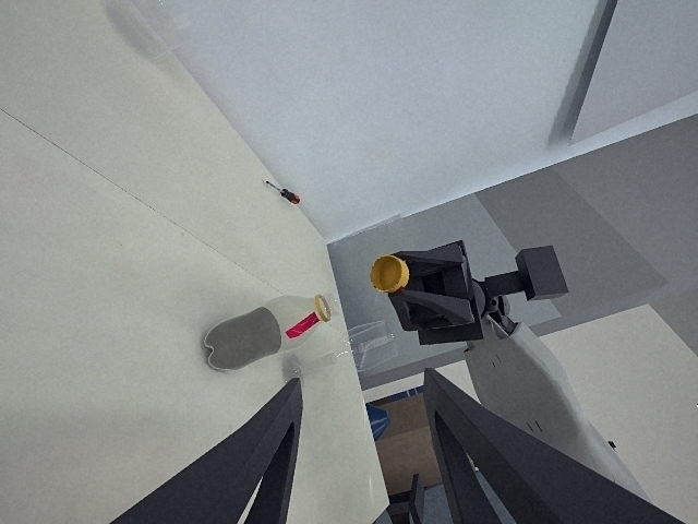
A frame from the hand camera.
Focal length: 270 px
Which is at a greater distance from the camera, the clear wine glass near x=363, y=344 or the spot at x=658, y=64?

the spot at x=658, y=64

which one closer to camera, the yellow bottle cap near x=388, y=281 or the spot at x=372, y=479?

the yellow bottle cap near x=388, y=281

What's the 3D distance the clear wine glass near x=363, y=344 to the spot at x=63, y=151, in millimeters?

roughly 388 mm

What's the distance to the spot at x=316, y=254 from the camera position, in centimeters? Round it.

roughly 88 cm

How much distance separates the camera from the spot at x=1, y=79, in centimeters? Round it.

roughly 22 cm

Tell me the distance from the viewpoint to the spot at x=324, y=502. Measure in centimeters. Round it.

roughly 40 cm

